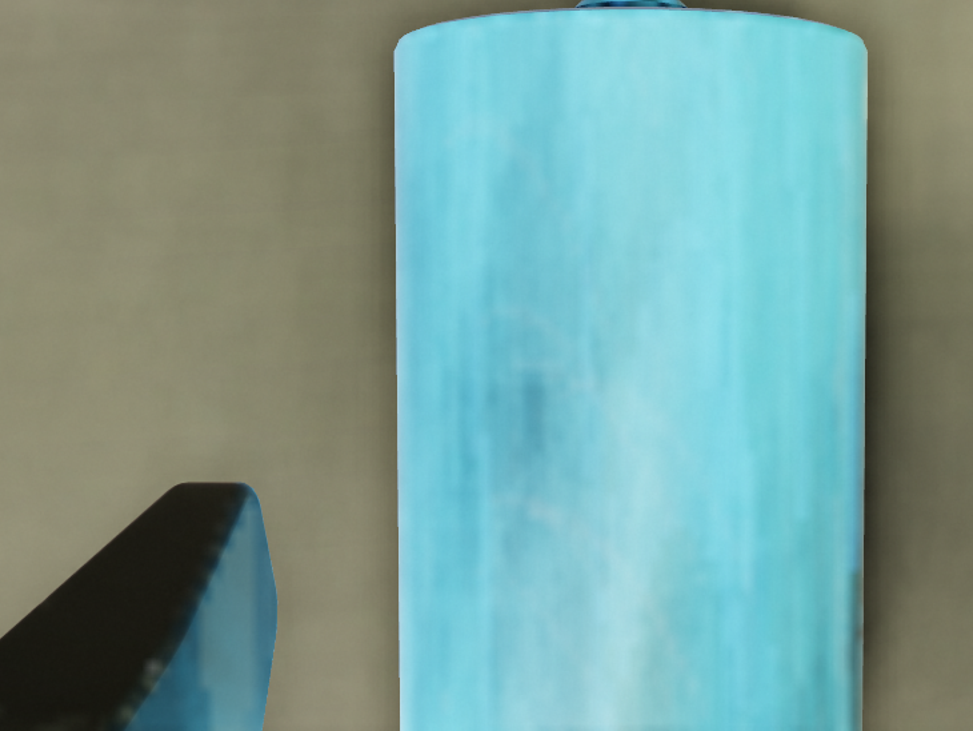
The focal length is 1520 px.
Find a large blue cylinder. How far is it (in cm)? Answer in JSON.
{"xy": [604, 456], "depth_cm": 9.2}
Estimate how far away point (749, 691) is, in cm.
9.4
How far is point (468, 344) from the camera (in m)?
0.095
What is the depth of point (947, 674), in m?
0.126
